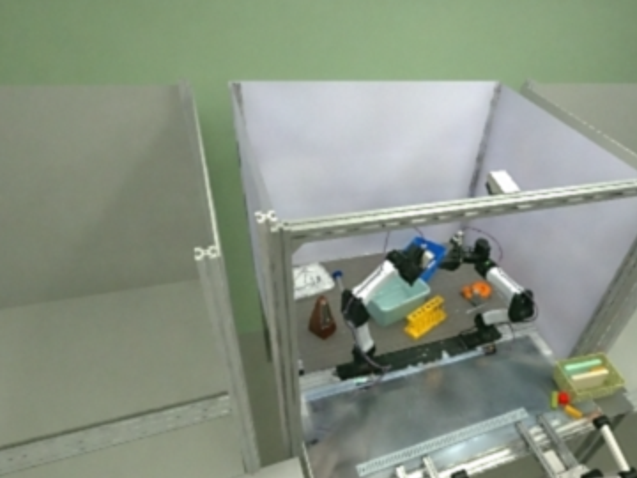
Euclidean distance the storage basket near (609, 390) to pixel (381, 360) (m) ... 1.0
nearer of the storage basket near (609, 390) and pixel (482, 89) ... storage basket near (609, 390)
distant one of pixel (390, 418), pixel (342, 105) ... pixel (342, 105)
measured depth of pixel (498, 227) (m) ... 2.2
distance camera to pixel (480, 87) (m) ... 2.1
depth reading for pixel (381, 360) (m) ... 1.9
